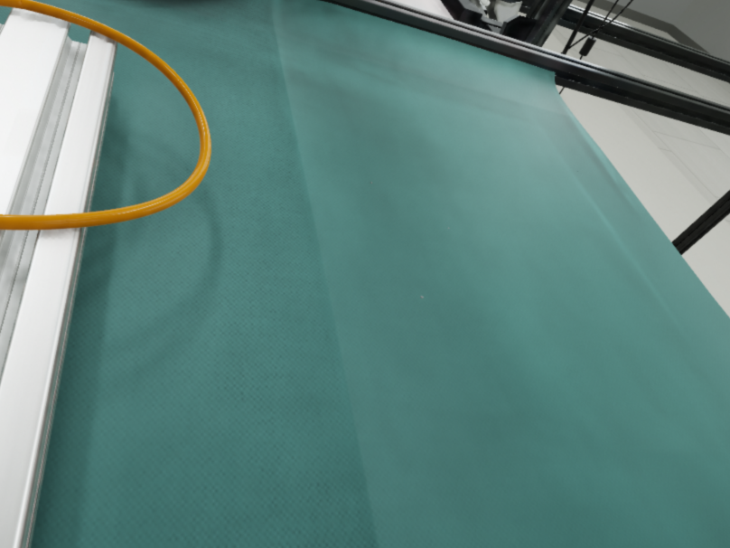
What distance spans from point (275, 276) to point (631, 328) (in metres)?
0.18

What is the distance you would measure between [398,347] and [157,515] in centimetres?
10.2

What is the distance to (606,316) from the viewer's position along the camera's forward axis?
28.1 centimetres

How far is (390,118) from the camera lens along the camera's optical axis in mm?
331

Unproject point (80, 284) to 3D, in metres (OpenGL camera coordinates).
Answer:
(-0.092, -0.003, -0.172)

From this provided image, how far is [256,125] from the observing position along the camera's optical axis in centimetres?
27.0

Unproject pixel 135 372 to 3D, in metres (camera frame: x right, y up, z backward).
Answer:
(-0.068, -0.029, -0.161)

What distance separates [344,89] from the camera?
0.33 m

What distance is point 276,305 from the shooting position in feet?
0.66

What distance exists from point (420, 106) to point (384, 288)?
0.570ft

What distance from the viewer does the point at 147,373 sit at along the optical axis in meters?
0.16

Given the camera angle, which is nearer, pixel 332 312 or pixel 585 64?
pixel 332 312

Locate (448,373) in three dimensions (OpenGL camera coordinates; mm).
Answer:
(30, -36, -213)

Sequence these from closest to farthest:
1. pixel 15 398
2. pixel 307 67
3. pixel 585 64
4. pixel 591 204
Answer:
1. pixel 15 398
2. pixel 307 67
3. pixel 591 204
4. pixel 585 64

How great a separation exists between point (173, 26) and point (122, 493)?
0.26 metres

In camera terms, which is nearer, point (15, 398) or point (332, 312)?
point (15, 398)

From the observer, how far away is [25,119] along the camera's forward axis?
0.548 feet

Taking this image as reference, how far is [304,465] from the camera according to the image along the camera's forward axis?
165 mm

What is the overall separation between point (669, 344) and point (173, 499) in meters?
0.24

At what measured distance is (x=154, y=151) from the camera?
0.747ft

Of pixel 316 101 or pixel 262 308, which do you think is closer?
pixel 262 308

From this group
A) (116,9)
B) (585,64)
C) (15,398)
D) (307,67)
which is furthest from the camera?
(585,64)

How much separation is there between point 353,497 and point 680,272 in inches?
10.37
